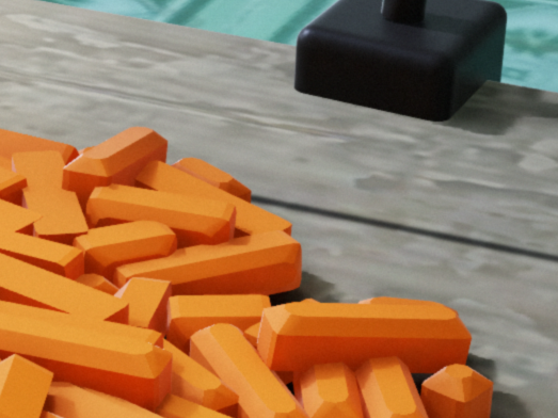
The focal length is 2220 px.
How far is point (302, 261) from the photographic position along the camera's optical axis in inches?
13.38

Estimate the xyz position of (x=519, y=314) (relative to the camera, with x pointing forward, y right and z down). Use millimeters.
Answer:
(328, 36, 16)

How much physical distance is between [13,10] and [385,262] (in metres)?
0.12

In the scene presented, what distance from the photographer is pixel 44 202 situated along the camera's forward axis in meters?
0.33

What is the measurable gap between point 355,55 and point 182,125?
3.4 cm

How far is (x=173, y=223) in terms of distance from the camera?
1.067 feet

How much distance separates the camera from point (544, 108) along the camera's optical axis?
399 millimetres

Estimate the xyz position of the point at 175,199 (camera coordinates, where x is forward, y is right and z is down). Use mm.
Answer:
(329, -15, -1)

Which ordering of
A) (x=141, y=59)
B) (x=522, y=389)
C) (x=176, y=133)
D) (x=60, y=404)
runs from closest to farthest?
(x=60, y=404), (x=522, y=389), (x=176, y=133), (x=141, y=59)

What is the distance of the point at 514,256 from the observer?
0.34 meters

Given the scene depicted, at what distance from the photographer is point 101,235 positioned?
321 mm

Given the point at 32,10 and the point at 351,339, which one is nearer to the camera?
the point at 351,339

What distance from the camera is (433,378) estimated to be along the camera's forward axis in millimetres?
296

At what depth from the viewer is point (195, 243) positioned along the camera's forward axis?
32.5 centimetres

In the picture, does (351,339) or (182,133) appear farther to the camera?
(182,133)

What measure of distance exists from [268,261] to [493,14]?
0.10 m

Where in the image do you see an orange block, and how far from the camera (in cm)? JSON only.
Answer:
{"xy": [455, 400], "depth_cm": 29.3}

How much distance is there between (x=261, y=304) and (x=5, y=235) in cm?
3.8
